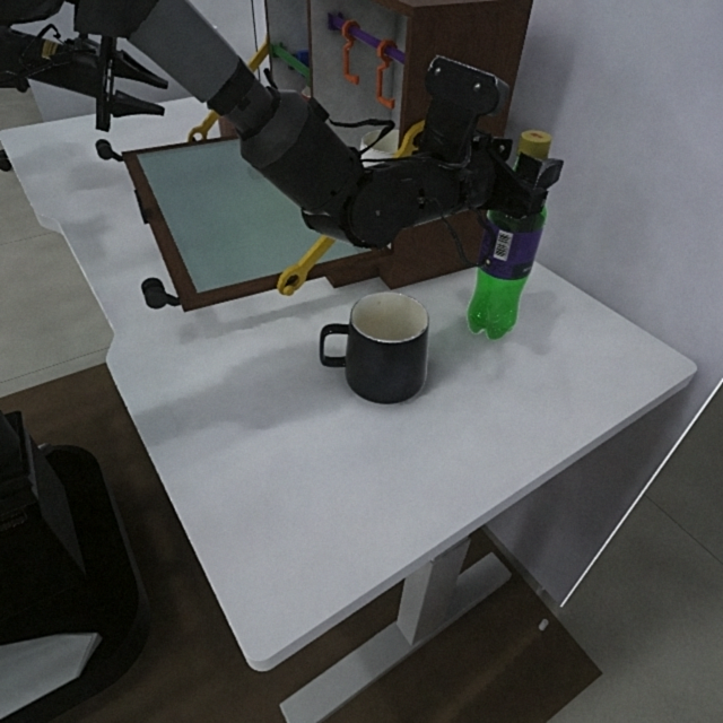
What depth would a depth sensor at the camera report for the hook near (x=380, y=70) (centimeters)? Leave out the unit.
65.4
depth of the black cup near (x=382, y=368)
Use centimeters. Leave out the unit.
54.8
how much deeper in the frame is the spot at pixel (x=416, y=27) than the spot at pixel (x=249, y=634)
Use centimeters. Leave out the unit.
10.6
